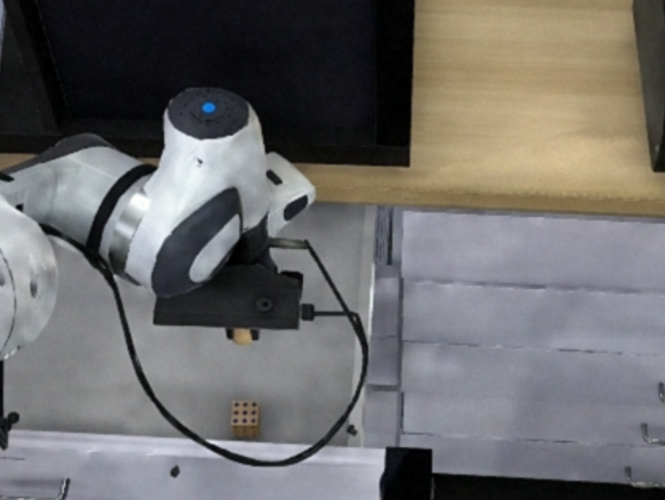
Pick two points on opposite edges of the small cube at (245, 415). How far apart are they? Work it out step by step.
Actual span ≈ 3.7 cm
Edge pixels: (245, 400), (245, 435)
Span in the image = 435 − 400 = 35 px
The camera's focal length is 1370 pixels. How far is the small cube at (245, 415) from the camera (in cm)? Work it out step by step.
Distance = focal length × actual span ÷ span in the image = 1370 × 3.7 ÷ 35 = 144.8 cm
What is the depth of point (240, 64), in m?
1.393
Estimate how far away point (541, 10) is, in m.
1.628
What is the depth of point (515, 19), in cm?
161.9
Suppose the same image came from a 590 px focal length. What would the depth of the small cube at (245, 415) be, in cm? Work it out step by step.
Distance = focal length × actual span ÷ span in the image = 590 × 3.7 ÷ 35 = 62.4 cm
